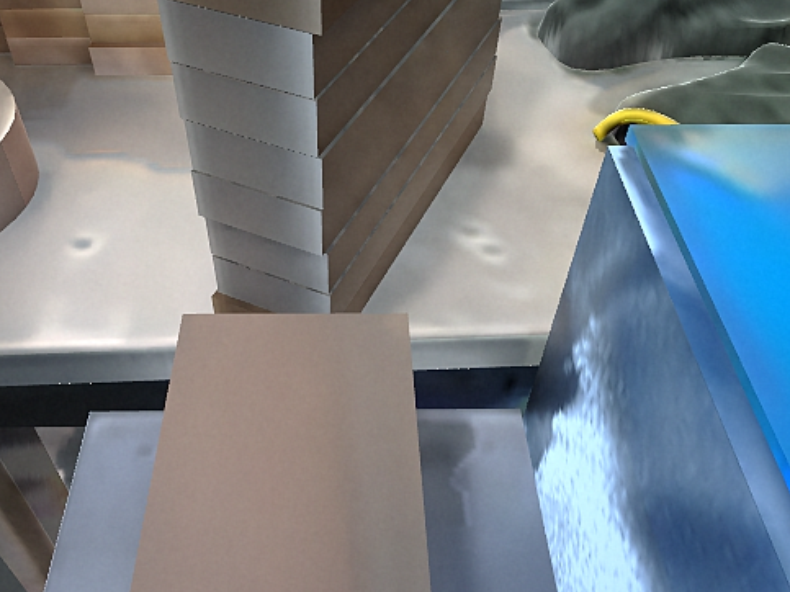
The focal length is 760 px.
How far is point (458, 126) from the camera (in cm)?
32.9
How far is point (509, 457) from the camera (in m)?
0.220
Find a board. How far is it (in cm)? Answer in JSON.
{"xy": [300, 260], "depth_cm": 24.2}
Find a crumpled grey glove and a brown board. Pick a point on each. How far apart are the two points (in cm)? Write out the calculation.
Crumpled grey glove: at (589, 28), depth ≈ 40.2 cm
Brown board: at (59, 25), depth ≈ 39.4 cm
Difference across the image ≈ 27.9 cm
Depth difference = 40.2 − 39.4 = 0.8 cm
Straight-line distance = √(difference across the image² + depth difference²) = √(27.9² + 0.8²) = 27.9 cm
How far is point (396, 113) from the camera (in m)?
0.253
